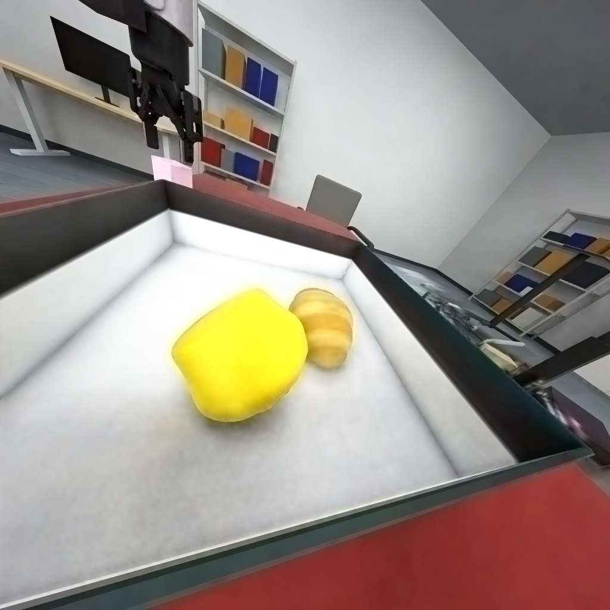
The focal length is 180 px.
The point at column 507, row 513 or the yellow rounded block at column 229, row 356, farther from camera?
The point at column 507, row 513 lies farther out.

Length of the straight line joining the point at column 69, row 471 and the yellow rounded block at column 229, row 356?
They're about 3.0 inches apart.

Is it more than 10 inches from the camera to the point at column 111, row 313? Reply YES or NO.
NO

From this vantage point, how far off is the point at column 17, row 414?
It's about 3.0 inches away.

Distance between the point at column 204, row 267 and the point at column 507, row 513 please
12.6 inches

